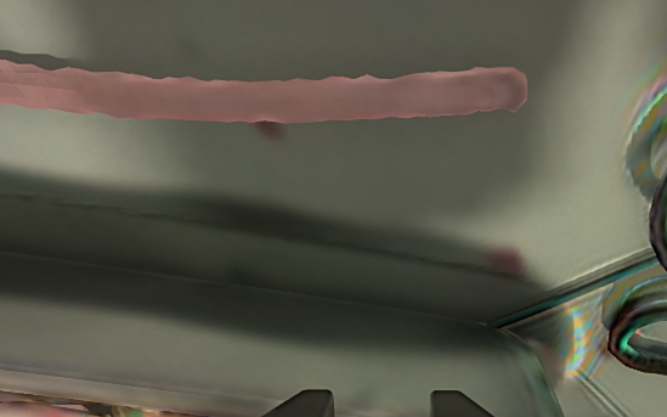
What depth would a depth sensor at the camera report for the long pink strip located at (158, 99) (inches)? Number only. -> 6.0
Could you tell me how far apart the surface at (85, 398) and the long pink strip located at (158, 99) really are (inches)? Number only. -> 2.1
Distance of the surface at (85, 398) from the lens (inches)? Number only. -> 5.9
For this image, determine the depth of the surface at (103, 381). I need it in inches. Number only. -> 5.9
Find the real distance, not the image one, between the surface at (116, 316) and the surface at (134, 350). I need it in inches. Number only. -> 0.4
Need depth of the surface at (134, 350) from the camera. I need it in inches. Number only. -> 6.4
How far are the surface at (103, 381) and the surface at (287, 370) from each other (inches)? Number only. -> 1.4
how far away is the surface at (287, 370) from the camera in this shot
I need it in inches. Number only. -> 6.5
